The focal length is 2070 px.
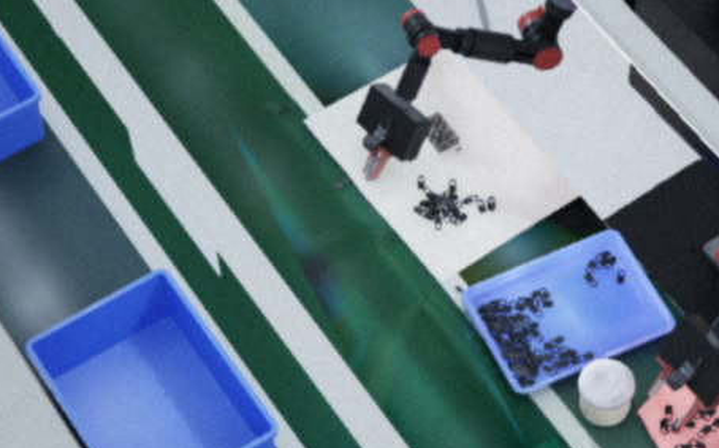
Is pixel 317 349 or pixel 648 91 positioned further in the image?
pixel 648 91

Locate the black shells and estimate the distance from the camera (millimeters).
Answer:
(547, 358), 3845 millimeters

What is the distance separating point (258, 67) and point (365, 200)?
405mm

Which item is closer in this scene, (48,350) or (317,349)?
(317,349)

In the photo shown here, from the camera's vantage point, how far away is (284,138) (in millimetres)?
4171

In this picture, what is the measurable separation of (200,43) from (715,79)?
3.923 feet

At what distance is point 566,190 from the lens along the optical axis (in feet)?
13.315

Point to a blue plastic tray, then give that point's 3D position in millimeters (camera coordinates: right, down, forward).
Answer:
(610, 331), at (470, 202, 3873)

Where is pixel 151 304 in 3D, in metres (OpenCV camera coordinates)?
(-0.391, 0.152, 3.885)

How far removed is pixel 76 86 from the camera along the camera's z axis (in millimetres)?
4273

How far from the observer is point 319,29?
14.167 feet

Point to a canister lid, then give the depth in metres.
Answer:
[616, 391], 3.714 metres

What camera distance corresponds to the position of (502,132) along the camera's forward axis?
163.21 inches

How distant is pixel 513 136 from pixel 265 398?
75.7 cm

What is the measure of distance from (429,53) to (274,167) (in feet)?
1.381

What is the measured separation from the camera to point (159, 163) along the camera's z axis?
9.503 feet

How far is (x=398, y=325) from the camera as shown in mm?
3913

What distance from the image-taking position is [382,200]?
160.16 inches

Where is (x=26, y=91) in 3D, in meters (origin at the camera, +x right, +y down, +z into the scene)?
(-0.667, -0.266, 4.149)
